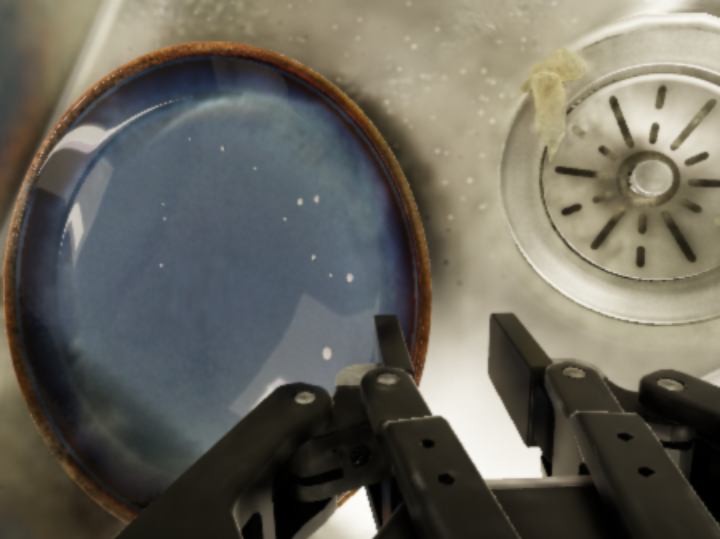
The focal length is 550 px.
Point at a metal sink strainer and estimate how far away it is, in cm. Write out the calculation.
Pixel: (648, 189)
Endpoints: (660, 71), (660, 281)
Span in pixels = 281 - 71 = 210 px
True span: about 8.3 cm
Depth = focal length * true span / span in pixels = 550 * 8.3 / 210 = 21.7 cm
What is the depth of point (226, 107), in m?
0.257
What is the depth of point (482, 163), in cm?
23.6
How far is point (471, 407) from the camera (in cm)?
23.3
